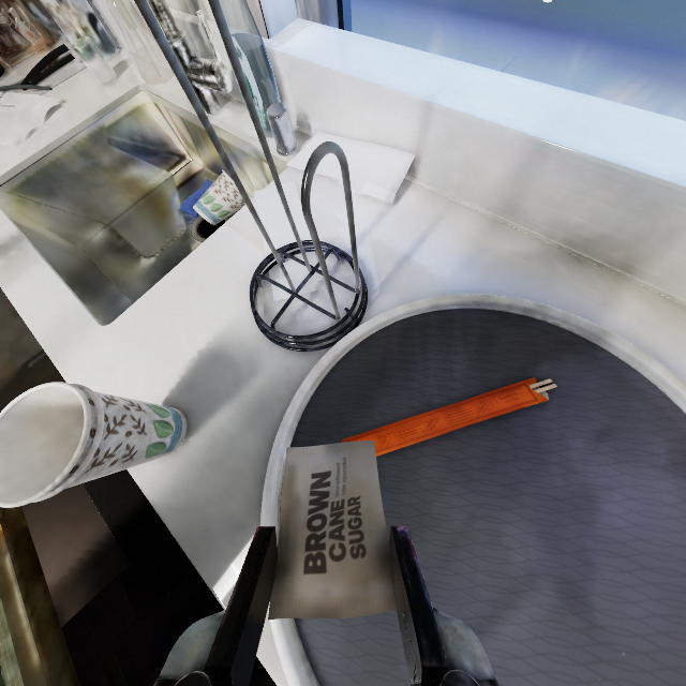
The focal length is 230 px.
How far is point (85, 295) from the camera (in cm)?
43.1
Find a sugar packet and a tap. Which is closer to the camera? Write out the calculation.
Sugar packet: pixel (327, 583), depth ≈ 9.2 cm
Tap: pixel (219, 69), depth ≈ 41.8 cm
Compare the depths: 9.2 < 41.8
Answer: sugar packet
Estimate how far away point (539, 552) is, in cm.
20.5
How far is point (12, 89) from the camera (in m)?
0.644
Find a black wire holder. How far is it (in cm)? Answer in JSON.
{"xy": [306, 194], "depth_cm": 12.4}
